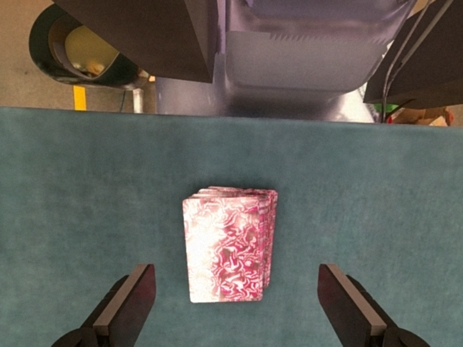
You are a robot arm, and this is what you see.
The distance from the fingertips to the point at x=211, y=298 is 0.08m.
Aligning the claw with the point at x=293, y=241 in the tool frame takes 0.05m right and 0.02m down.
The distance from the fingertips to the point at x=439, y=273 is 0.21m.
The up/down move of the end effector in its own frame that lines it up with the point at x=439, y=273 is 0.05m down.
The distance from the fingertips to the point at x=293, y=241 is 0.09m.
